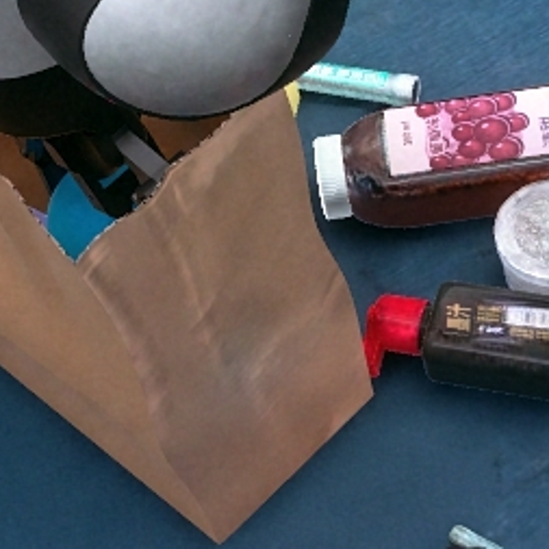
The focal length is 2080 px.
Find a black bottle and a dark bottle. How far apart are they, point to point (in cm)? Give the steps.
Black bottle: at (511, 326), depth ≈ 96.6 cm
Dark bottle: at (450, 179), depth ≈ 101.6 cm
Gap across the image ≈ 7.2 cm
Depth gap = 101.6 − 96.6 = 5.0 cm
Total distance = √(gap across the image² + depth gap²) = √(7.2² + 5.0²) = 8.8 cm
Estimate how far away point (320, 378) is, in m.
0.941
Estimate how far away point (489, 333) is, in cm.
96.6
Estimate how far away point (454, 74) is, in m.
1.105
